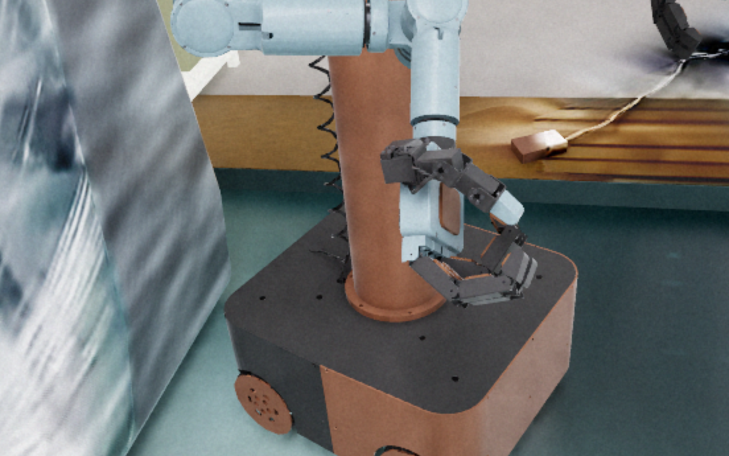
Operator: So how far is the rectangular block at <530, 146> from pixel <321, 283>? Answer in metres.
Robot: About 0.95 m.
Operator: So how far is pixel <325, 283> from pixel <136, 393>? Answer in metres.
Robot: About 0.41 m.
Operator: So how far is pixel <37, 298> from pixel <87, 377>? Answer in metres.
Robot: About 0.18 m.
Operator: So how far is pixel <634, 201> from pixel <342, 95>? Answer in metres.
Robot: About 1.17 m.
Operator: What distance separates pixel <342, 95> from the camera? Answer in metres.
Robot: About 1.18 m.
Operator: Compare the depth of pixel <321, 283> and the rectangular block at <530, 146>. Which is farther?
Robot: The rectangular block at <530, 146>.
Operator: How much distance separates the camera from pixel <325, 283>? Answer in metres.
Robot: About 1.47 m.
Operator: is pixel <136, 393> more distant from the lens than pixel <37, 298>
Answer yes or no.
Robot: Yes.
